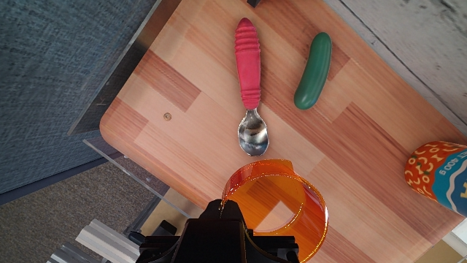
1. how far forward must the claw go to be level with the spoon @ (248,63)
2.6 cm
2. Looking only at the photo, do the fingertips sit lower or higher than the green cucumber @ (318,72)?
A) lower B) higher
A
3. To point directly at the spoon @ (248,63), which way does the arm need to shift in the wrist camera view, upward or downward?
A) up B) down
A
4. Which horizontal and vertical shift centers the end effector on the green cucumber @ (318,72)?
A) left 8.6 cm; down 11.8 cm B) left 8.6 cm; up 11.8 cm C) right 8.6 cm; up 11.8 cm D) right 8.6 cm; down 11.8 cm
C
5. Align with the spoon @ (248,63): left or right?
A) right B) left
A
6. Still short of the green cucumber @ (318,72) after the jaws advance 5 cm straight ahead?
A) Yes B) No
B
